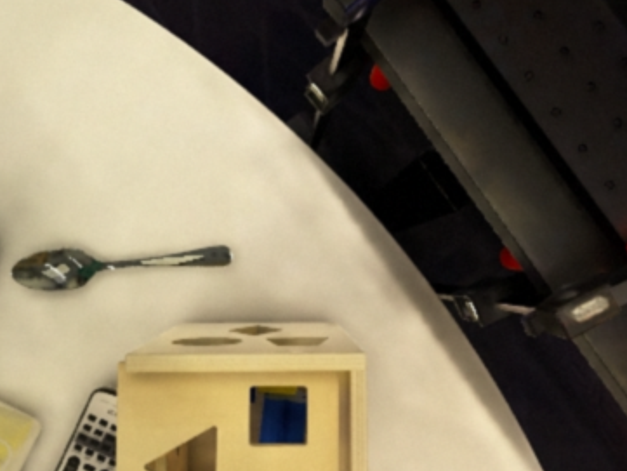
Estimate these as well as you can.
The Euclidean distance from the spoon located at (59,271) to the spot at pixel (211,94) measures 8 inches.
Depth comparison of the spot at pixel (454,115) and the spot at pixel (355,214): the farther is the spot at pixel (355,214).
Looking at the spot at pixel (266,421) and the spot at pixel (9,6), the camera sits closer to the spot at pixel (266,421).
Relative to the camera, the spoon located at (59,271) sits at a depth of 15 inches.
